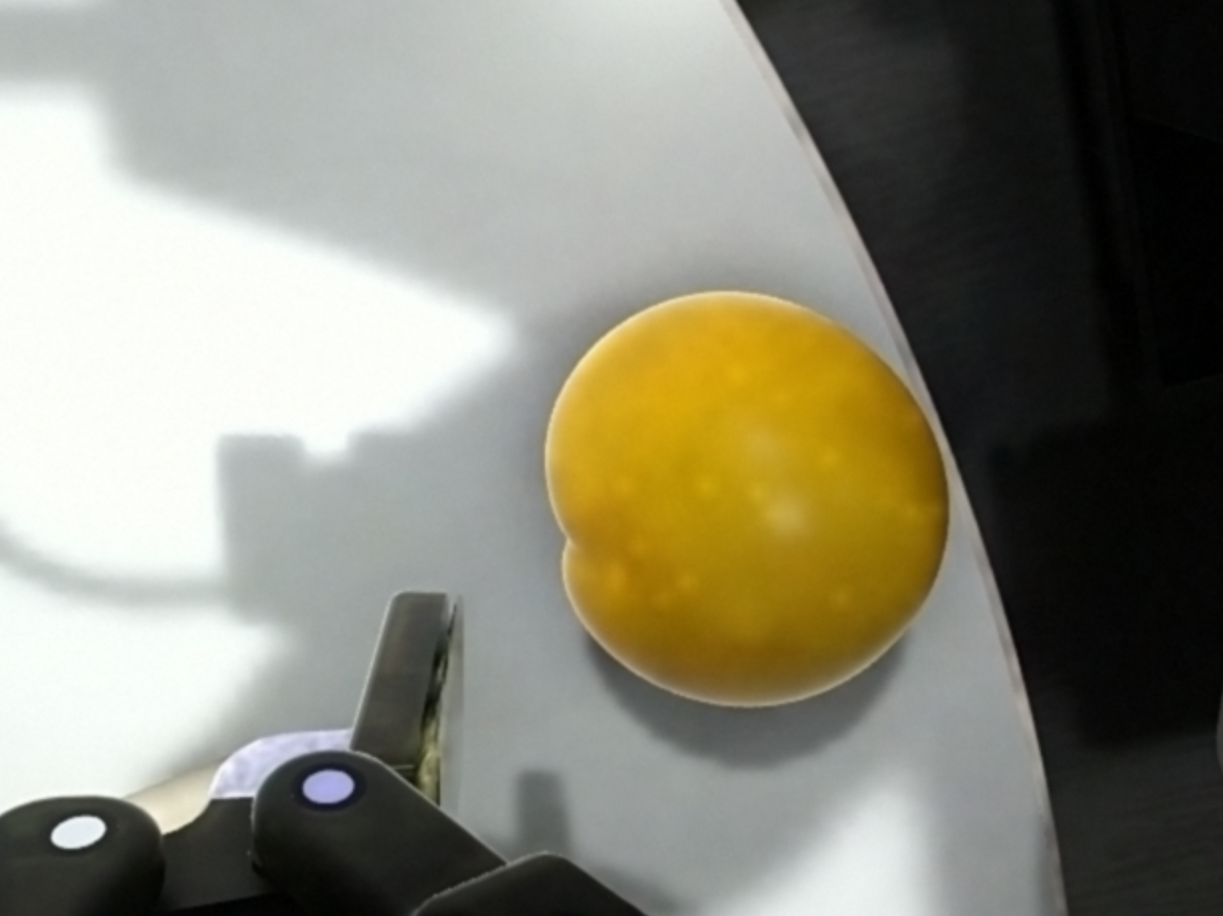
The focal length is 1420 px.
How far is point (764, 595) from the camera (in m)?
0.190
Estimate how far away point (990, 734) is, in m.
0.256
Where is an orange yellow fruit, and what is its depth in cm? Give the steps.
Pixel: (766, 552)
Endpoints: (714, 291), (784, 703)
Size in pixels = sqrt((784 - 714)^2 + (703 - 291)^2) = 418 px
Actual size: about 6.0 cm
Depth = focal length * actual size / size in pixels = 1420 * 6.0 / 418 = 20.4 cm
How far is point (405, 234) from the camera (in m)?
0.228
